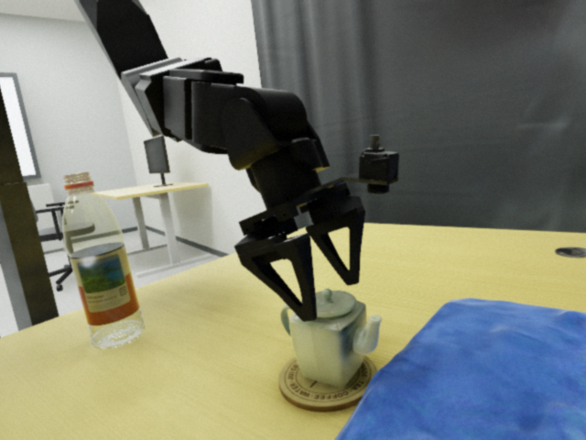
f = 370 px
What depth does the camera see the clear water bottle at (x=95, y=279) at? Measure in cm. 46.2
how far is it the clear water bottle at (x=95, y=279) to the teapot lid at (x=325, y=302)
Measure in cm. 29.1
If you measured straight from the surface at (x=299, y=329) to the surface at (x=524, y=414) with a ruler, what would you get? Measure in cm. 17.8
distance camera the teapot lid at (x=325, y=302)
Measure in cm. 34.6
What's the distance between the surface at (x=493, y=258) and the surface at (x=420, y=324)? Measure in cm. 28.0
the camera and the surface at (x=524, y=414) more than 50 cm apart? no
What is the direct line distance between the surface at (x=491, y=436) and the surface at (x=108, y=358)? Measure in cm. 41.5
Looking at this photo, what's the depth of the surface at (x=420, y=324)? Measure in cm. 44.4
